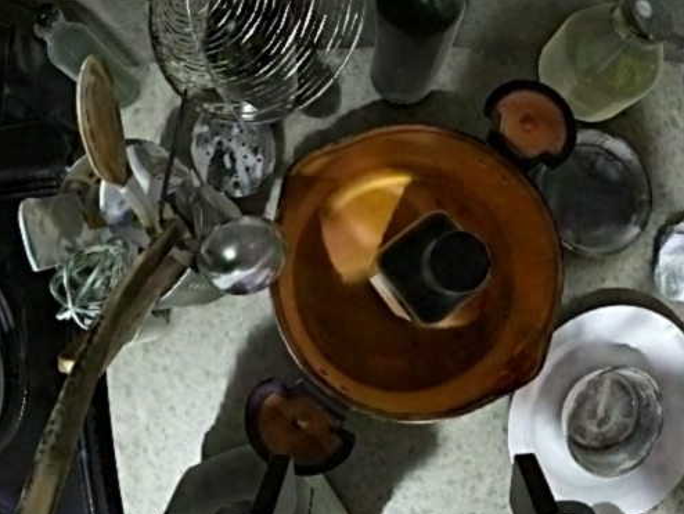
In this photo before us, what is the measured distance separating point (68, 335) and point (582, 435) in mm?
529

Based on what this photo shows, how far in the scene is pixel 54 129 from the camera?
0.461 m

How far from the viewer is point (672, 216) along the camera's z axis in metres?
0.531

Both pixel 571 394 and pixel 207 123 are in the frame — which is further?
pixel 571 394

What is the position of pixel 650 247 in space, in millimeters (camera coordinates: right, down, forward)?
(331, -11, 529)

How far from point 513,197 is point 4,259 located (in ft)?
1.656

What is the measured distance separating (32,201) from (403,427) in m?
0.388

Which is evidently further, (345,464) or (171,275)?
(345,464)

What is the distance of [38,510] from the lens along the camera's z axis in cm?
17.2

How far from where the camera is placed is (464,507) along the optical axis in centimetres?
51.5

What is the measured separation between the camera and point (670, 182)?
0.534 m

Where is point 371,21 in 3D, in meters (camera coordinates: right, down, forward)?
(0.025, -0.222, 0.489)

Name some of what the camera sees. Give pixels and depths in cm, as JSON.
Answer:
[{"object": "steel skimmer", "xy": [213, 173], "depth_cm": 34.7}, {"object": "metal ladle", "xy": [236, 257], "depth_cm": 32.5}, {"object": "grey spatula", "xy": [67, 216], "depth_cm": 36.3}]

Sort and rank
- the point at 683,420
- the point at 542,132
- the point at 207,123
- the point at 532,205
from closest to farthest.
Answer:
the point at 207,123
the point at 542,132
the point at 532,205
the point at 683,420

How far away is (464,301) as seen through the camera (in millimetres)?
323

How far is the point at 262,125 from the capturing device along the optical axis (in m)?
0.358

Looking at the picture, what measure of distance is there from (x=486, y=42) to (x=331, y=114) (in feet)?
0.588

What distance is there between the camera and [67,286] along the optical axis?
0.304 metres
